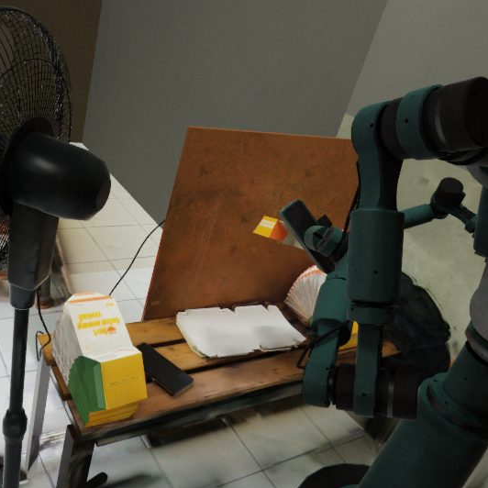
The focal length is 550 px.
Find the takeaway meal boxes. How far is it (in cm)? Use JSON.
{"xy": [117, 367], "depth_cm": 103.9}
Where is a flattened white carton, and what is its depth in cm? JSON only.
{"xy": [243, 339], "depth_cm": 145.0}
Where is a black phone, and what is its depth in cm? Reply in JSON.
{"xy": [155, 365], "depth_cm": 128.7}
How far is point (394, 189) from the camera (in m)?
0.690
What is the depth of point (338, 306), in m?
0.789
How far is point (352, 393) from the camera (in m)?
0.677
